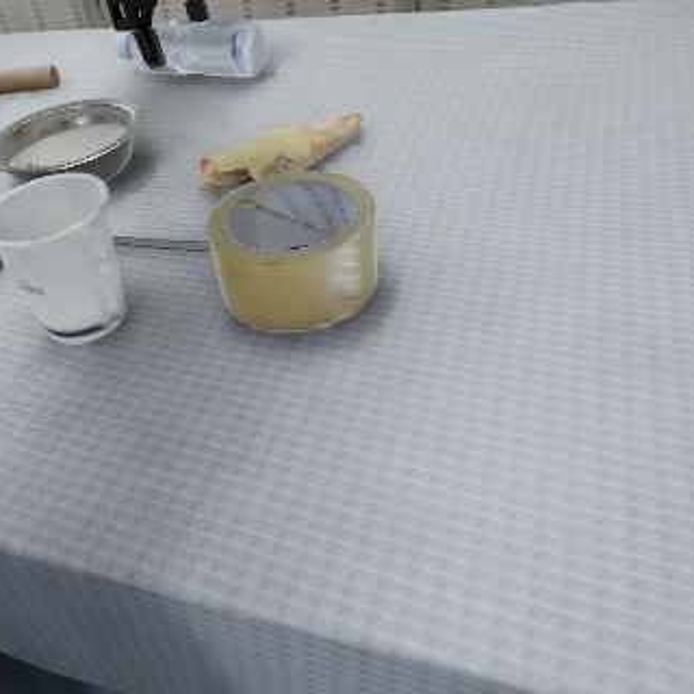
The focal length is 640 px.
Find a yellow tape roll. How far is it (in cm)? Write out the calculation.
Pixel: (322, 287)
Edge pixels: (212, 251), (376, 251)
Size in the image = 376 − 212 = 164 px
Real size ≈ 9.5 cm
Depth = focal length × real size ÷ size in the image = 640 × 9.5 ÷ 164 = 37.1 cm
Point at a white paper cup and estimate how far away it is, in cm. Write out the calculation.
Pixel: (68, 291)
Edge pixels: (38, 177), (63, 342)
Size in the image = √((63 − 38)² + (342 − 177)²) = 167 px
Real size ≈ 10.2 cm
Depth = focal length × real size ÷ size in the image = 640 × 10.2 ÷ 167 = 39.1 cm
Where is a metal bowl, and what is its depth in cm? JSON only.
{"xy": [16, 137], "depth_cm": 58.1}
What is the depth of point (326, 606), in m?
0.26
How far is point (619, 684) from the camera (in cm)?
22.0
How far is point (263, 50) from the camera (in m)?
0.67
